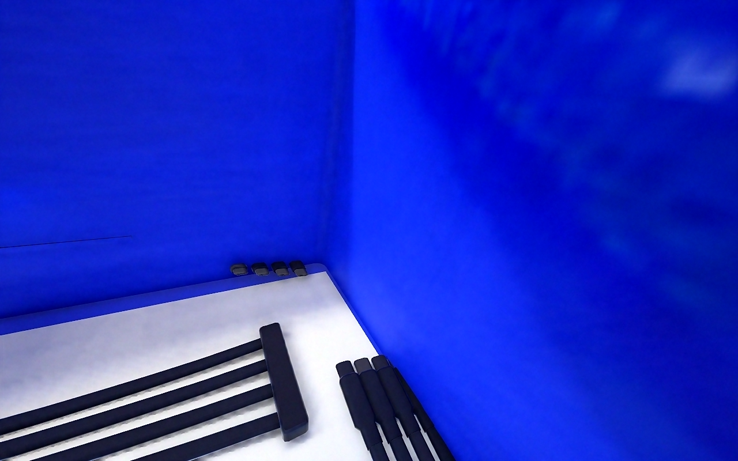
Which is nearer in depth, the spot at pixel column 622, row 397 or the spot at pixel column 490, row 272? It looks like the spot at pixel column 622, row 397 is nearer.
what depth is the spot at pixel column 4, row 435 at 8.8 centimeters, roughly.
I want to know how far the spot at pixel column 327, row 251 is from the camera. Maybe 19.2 centimeters.
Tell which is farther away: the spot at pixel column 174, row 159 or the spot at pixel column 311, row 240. The spot at pixel column 311, row 240.
